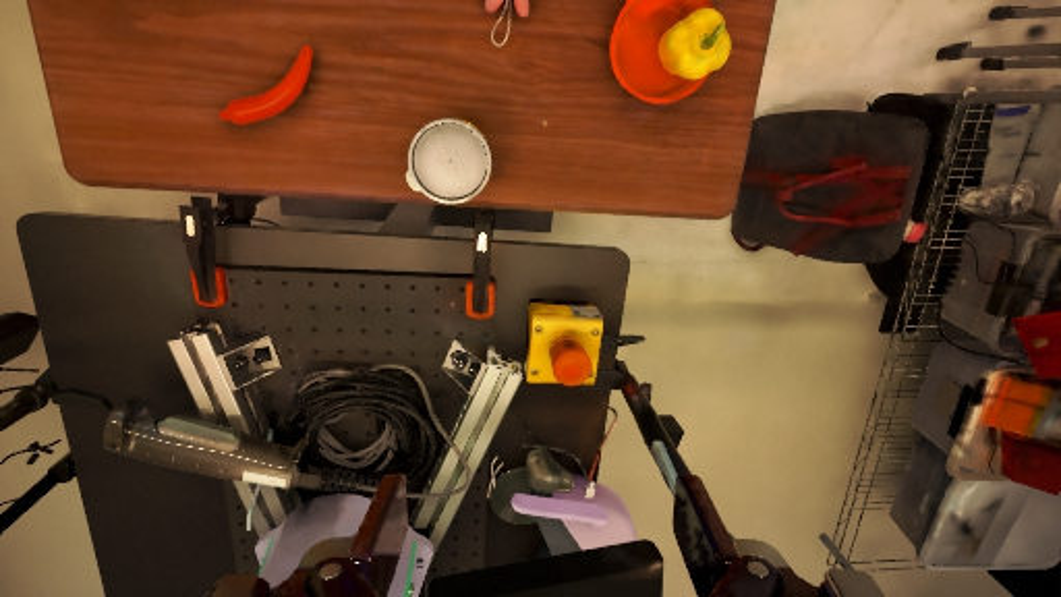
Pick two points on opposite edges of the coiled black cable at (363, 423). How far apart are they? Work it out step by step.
Actual size ≈ 15.7 cm
Opposite edges: (282, 413), (435, 433)
Size in pixels = √((435 − 282)² + (433 − 413)²) = 154 px
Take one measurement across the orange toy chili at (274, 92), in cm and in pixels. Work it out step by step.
Actual size ≈ 7.6 cm
Opposite edges: (236, 122), (310, 66)
Size in pixels = √((310 − 236)² + (122 − 66)²) = 93 px
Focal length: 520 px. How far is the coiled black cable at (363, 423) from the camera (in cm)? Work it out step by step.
Distance = focal length × actual size ÷ size in pixels = 520 × 15.7 ÷ 154 = 53.0 cm
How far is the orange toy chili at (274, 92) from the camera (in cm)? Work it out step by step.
Distance = focal length × actual size ÷ size in pixels = 520 × 7.6 ÷ 93 = 42.5 cm
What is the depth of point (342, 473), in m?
0.560
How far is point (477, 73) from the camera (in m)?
0.445
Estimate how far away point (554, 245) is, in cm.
55.3
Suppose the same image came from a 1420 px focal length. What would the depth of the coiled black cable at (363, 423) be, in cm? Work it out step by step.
Distance = focal length × actual size ÷ size in pixels = 1420 × 15.7 ÷ 154 = 144.8 cm
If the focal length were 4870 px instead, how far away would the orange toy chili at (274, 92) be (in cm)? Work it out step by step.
Distance = focal length × actual size ÷ size in pixels = 4870 × 7.6 ÷ 93 = 398.0 cm
